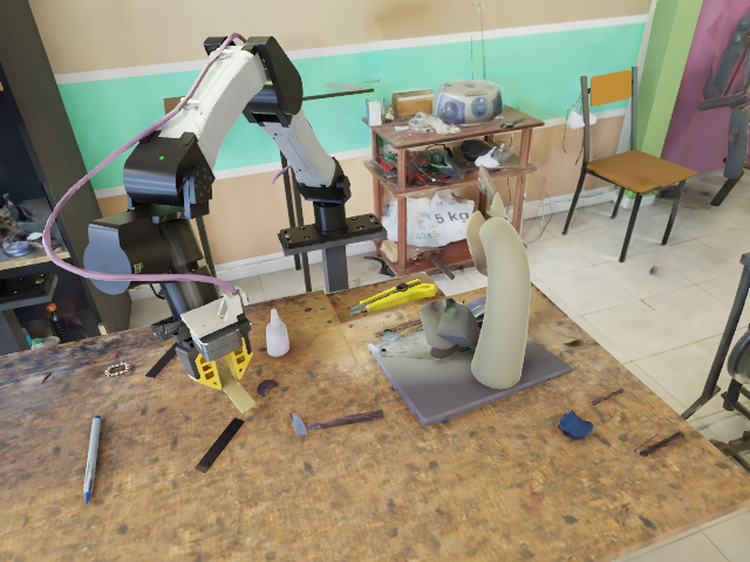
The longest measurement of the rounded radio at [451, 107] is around 29.0 cm.
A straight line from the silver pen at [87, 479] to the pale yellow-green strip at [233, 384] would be 18.0 cm long.
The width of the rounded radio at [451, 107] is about 17.8 cm.
